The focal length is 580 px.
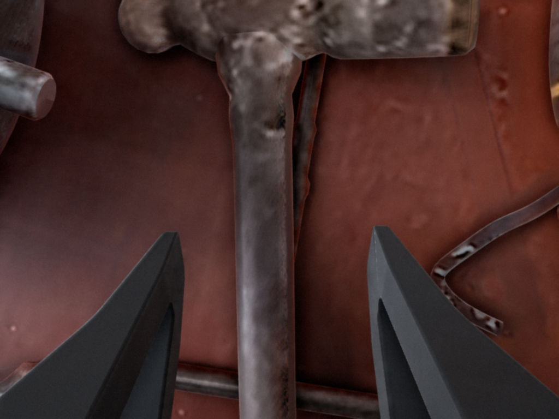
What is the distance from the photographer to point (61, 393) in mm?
76

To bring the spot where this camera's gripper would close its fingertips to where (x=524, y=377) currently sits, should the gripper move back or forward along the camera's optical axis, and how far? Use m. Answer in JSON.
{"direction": "back", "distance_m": 0.051}

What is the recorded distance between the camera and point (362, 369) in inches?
7.25

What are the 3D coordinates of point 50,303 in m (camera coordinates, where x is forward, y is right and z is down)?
(0.182, -0.071, 0.029)

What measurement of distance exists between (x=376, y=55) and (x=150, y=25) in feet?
0.201

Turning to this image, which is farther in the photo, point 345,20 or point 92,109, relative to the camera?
point 92,109

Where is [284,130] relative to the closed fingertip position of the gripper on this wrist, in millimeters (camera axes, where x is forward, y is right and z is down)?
(29, 2, -30)

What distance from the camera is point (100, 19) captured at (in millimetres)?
176

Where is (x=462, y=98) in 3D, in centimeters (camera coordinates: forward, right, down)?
(17.8, 5.6, -3.4)

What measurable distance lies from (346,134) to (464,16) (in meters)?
0.053

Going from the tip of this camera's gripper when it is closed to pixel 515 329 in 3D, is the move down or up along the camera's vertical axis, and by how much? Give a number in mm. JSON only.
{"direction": "down", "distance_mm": 29}

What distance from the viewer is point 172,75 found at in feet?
0.581

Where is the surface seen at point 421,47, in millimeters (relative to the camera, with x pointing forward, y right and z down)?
(145, 35, -40)

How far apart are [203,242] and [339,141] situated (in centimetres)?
5.2

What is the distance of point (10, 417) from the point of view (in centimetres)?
7.2

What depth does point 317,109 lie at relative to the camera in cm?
17.8

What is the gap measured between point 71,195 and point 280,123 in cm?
7.1

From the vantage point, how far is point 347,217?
0.592 ft

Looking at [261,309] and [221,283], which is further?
[221,283]

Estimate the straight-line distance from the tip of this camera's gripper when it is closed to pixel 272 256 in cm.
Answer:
3.0

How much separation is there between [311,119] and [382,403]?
0.283ft

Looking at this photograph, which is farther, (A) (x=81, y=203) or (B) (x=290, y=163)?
(A) (x=81, y=203)

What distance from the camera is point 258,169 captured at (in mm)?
154

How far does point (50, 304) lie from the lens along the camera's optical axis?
0.598 ft

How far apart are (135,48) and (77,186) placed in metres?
0.046
